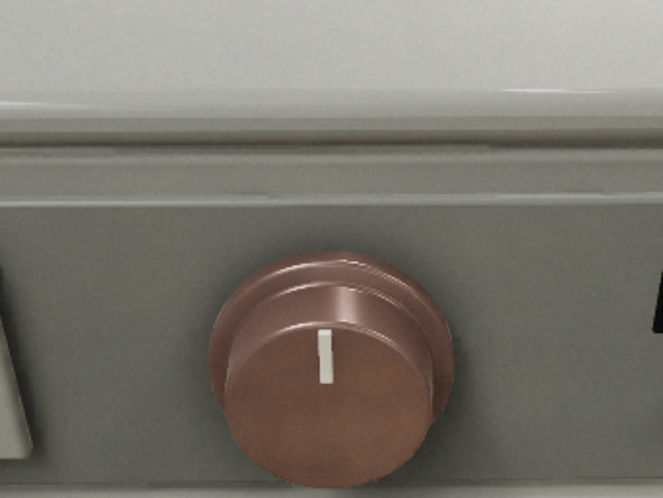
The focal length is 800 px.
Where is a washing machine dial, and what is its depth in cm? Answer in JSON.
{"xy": [315, 326], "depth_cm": 14.0}
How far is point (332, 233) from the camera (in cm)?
15.3
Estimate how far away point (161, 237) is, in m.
0.153
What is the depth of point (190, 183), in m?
0.151
